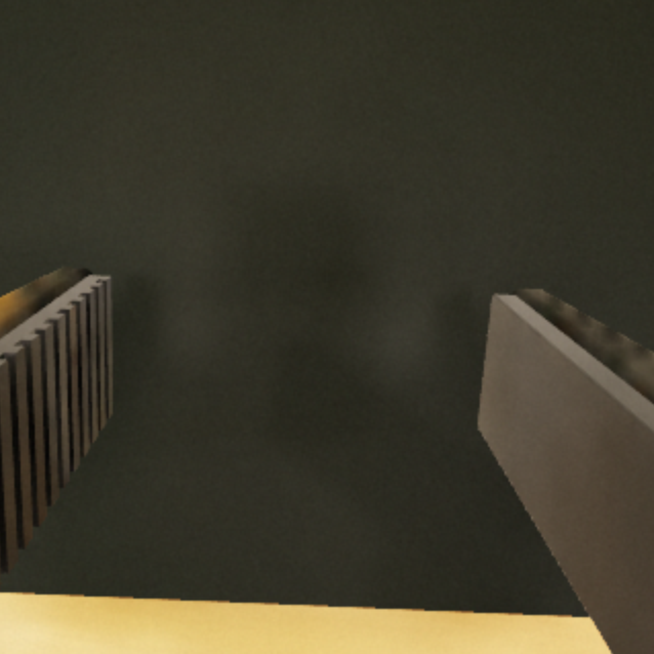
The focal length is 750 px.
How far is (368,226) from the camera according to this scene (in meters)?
0.151

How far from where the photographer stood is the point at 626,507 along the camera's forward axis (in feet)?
0.204

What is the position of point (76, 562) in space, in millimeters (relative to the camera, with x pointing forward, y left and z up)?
(150, 51, -48)

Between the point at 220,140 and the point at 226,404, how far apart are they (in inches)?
2.10

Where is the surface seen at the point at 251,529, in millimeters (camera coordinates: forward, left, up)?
(151, 15, -41)

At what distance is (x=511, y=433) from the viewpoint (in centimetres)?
9.4

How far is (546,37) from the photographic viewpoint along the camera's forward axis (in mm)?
151

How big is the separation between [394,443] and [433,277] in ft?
0.113

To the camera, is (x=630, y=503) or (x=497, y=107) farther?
(x=497, y=107)

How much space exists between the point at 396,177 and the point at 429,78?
2.1 cm

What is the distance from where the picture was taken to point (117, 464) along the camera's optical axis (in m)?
0.150

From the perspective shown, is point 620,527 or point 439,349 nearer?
point 620,527

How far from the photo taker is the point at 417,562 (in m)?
0.152

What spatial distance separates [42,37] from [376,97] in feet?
0.225

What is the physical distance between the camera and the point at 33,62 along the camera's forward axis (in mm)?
147

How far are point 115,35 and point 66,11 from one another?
0.011 meters

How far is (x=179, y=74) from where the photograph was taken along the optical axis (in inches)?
5.85

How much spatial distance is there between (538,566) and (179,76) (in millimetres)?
122

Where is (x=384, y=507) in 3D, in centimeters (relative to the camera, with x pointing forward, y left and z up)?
(15.2, -1.1, -3.6)

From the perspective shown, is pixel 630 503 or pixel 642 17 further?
pixel 642 17

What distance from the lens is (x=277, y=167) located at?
15.0cm
